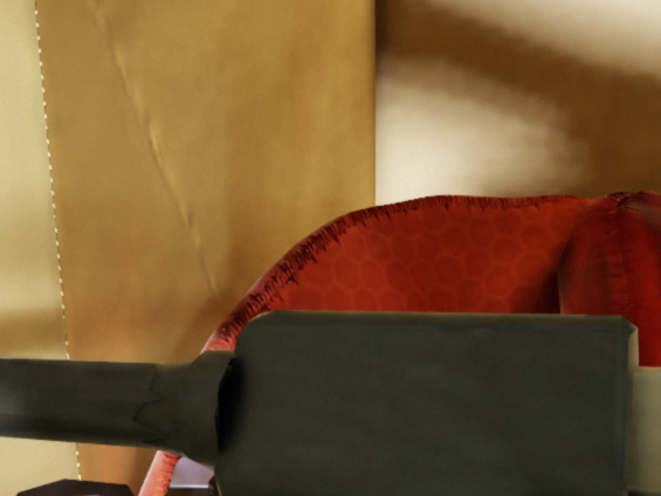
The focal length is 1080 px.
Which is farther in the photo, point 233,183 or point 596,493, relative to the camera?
point 233,183

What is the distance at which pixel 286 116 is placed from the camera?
25.9 cm

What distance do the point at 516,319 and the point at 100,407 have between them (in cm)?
3.0

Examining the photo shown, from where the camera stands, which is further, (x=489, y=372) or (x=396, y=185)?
(x=396, y=185)

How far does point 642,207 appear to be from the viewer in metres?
0.185

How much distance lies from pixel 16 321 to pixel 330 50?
18.3 centimetres

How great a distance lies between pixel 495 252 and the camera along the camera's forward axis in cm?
18.8

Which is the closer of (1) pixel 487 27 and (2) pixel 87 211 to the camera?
(2) pixel 87 211

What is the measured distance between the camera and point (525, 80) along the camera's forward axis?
362 mm

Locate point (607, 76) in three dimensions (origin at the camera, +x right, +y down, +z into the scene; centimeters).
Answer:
(9.3, -5.7, 35.5)

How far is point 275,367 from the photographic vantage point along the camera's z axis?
0.074 meters

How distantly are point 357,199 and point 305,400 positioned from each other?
283mm

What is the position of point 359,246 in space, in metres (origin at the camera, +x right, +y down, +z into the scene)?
(0.005, 0.000, 0.176)

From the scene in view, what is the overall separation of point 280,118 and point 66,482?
0.146 metres

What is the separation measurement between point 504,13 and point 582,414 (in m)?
0.308

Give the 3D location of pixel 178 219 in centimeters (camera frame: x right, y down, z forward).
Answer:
(-2.6, -0.5, 18.8)

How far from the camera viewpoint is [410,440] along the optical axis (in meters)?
0.069

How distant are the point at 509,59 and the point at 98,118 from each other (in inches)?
9.10

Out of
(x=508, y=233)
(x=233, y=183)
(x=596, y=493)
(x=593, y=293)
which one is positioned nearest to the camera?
(x=596, y=493)

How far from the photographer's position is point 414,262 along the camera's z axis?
0.182 m

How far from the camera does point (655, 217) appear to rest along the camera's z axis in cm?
17.9

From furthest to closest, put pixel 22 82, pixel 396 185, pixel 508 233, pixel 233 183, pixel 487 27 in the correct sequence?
1. pixel 396 185
2. pixel 487 27
3. pixel 233 183
4. pixel 508 233
5. pixel 22 82

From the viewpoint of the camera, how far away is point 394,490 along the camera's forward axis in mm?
68
